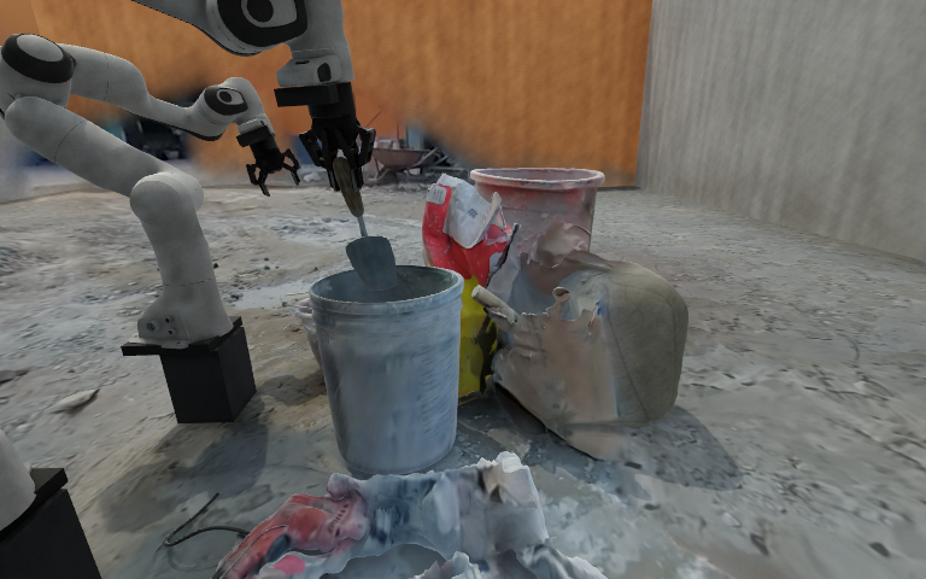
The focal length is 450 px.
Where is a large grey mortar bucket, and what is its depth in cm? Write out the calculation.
Location: (376, 364)
Edges: (323, 370), (459, 370)
Apparent size = 459 - 323 = 136 px
Physical size ≈ 27.2 cm
Distance from the camera = focal length · physical size / apparent size = 450 · 27.2 / 136 = 90.0 cm
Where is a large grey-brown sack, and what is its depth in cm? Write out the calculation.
Location: (611, 332)
Edges: (490, 317), (678, 380)
Apparent size = √((678 - 490)² + (380 - 317)²) = 198 px
Physical size ≈ 40.9 cm
Distance from the camera = focal length · physical size / apparent size = 450 · 40.9 / 198 = 93.0 cm
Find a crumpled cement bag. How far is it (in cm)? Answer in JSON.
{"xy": [461, 525], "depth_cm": 67.3}
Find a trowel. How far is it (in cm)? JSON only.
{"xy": [379, 263], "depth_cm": 90.2}
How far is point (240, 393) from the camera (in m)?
1.18
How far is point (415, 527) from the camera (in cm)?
69.4
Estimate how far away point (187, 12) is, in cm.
65.4
